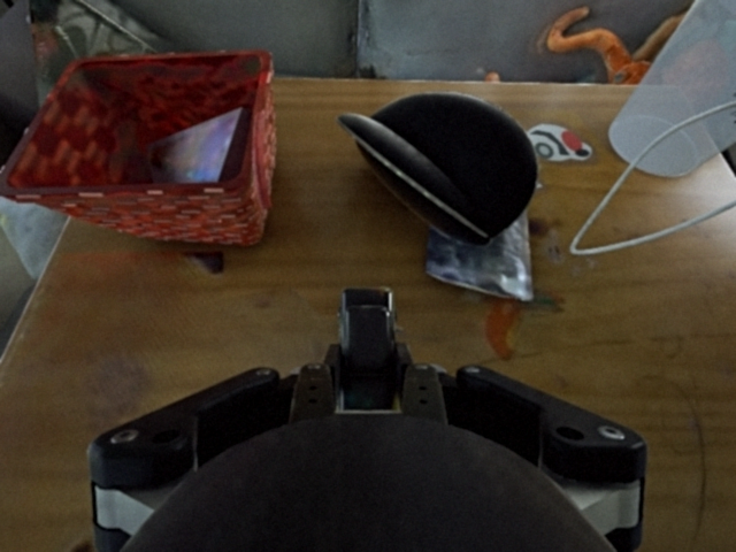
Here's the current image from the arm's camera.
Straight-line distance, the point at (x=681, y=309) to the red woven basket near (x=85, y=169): 0.448 m.
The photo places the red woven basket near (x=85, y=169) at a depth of 0.223 m.
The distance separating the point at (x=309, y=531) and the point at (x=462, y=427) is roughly 0.107 m.
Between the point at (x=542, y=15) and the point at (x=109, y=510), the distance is 1.199 m.
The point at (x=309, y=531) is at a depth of 0.025 m.
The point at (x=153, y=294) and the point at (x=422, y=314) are 0.210 m apart.
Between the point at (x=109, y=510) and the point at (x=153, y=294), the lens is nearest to the point at (x=109, y=510).
